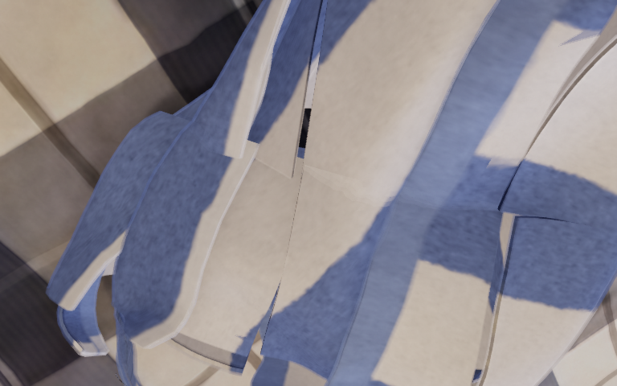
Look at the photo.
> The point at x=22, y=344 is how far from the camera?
39.1 centimetres
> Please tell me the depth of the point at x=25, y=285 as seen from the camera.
38.2 centimetres
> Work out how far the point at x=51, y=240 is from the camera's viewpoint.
37.5 centimetres
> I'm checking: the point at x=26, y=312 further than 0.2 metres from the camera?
Yes
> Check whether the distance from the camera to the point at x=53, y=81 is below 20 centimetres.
No
